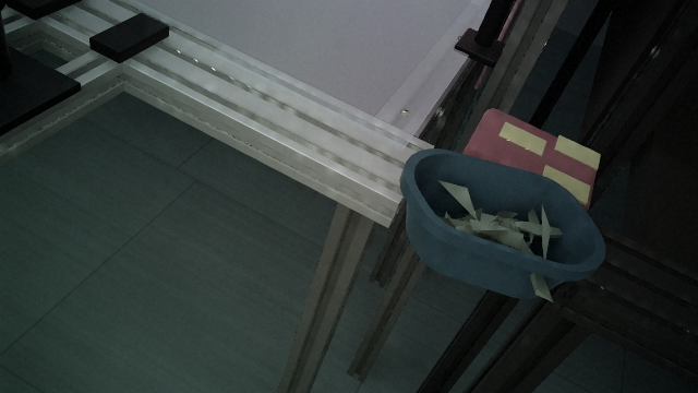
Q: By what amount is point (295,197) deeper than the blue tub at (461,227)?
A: 43.1 inches
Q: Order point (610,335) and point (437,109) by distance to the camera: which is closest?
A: point (610,335)
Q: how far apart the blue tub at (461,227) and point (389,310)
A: 25.4 inches
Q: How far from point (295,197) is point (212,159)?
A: 9.7 inches
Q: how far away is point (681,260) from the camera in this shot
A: 18.4 inches
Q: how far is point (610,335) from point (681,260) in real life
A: 4.2 inches
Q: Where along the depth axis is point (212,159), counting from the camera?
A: 59.5 inches
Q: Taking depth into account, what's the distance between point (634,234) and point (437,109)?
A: 8.3 inches
